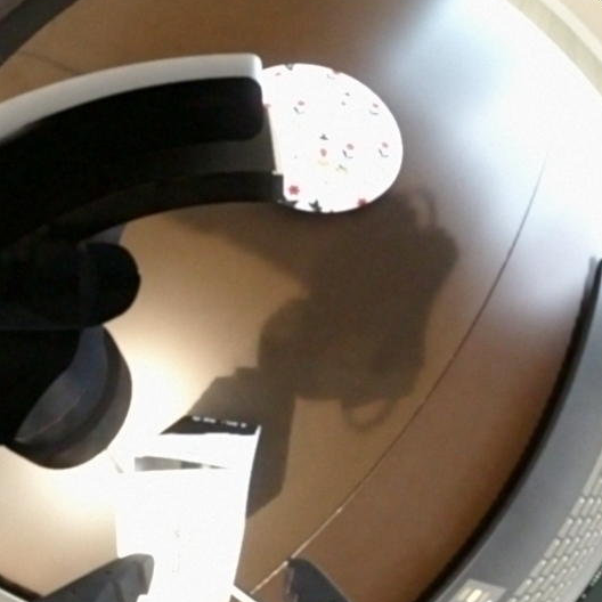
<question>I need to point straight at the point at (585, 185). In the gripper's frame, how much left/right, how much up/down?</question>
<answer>29.7 cm to the right and 18.9 cm up</answer>
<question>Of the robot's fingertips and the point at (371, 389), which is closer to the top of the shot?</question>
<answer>The point at (371, 389)</answer>
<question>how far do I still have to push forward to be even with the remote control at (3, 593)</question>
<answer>7.0 cm</answer>
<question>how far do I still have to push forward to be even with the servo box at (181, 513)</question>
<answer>1.4 cm</answer>
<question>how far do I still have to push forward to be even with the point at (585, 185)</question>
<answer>8.8 cm</answer>
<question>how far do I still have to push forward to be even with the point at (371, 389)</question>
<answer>8.5 cm</answer>
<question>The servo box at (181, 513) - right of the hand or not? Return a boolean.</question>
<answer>False</answer>
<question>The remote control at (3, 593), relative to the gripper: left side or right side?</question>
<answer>Left</answer>
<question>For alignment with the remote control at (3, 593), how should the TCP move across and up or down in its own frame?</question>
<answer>17.0 cm to the left and 12.6 cm down</answer>
